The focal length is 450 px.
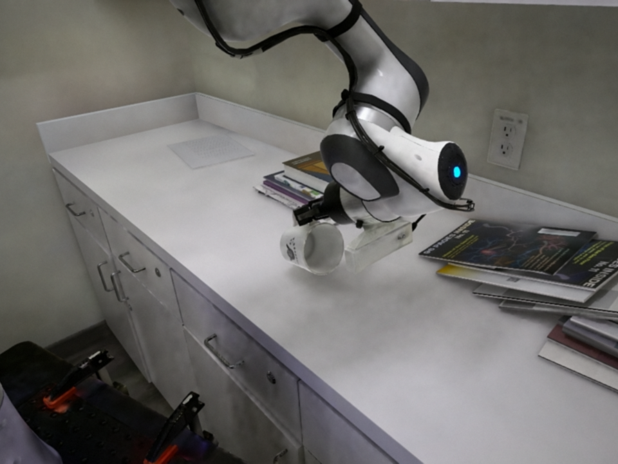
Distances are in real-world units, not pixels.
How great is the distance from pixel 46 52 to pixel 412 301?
4.750 feet

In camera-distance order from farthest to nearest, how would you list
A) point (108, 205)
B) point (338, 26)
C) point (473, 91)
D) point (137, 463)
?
1. point (108, 205)
2. point (473, 91)
3. point (137, 463)
4. point (338, 26)

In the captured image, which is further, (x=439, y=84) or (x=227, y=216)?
(x=227, y=216)

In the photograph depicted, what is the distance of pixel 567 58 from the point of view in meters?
0.795

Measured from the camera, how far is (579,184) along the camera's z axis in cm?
85.7

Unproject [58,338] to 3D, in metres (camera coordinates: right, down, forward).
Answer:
(-1.006, 0.427, 1.896)

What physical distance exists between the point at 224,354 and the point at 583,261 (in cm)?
70.3

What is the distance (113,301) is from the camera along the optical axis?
64.67 inches

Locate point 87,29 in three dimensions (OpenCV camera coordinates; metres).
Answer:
(-0.746, -0.682, 1.580)

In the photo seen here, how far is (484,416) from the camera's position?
59.2 cm

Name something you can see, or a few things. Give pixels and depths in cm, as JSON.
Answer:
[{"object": "paper", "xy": [219, 150], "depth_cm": 156.0}, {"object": "white mug", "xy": [295, 247], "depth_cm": 80.6}, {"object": "cabinet door", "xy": [102, 268], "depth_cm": 157.9}, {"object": "dark magazine", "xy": [464, 241], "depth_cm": 93.5}]

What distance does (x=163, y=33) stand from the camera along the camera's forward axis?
174.1 cm

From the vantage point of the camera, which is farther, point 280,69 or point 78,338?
point 78,338

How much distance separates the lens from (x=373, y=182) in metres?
0.528

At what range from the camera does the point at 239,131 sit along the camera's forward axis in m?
1.722

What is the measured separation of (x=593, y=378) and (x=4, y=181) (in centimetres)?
175.4

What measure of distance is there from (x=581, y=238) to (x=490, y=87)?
1.165 ft

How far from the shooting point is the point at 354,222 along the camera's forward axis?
68.8 centimetres
